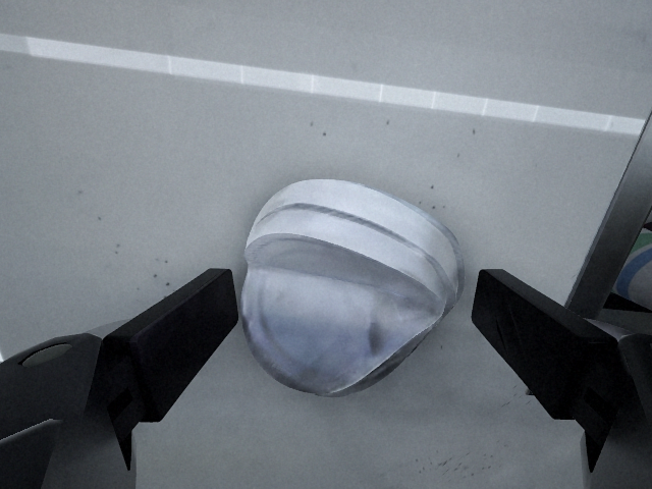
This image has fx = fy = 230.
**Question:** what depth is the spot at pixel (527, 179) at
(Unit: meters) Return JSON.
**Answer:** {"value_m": 0.08}

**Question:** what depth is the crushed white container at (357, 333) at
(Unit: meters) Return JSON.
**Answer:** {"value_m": 0.09}

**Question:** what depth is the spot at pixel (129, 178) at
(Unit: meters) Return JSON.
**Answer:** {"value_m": 0.10}

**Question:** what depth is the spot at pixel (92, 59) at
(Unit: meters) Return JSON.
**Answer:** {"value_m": 0.09}

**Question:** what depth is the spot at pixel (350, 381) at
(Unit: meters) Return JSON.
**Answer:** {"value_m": 0.09}

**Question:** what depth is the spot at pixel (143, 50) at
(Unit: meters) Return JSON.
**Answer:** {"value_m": 0.09}

